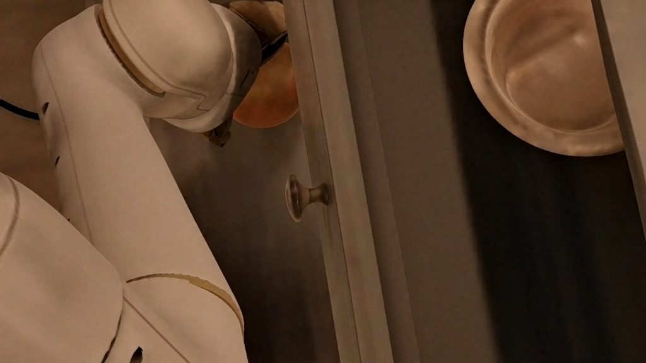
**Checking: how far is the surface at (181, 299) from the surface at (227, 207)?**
Looks like 53.7cm.

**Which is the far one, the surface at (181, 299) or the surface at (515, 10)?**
The surface at (515, 10) sits farther back.

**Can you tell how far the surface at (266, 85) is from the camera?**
I'd say 123.6cm.

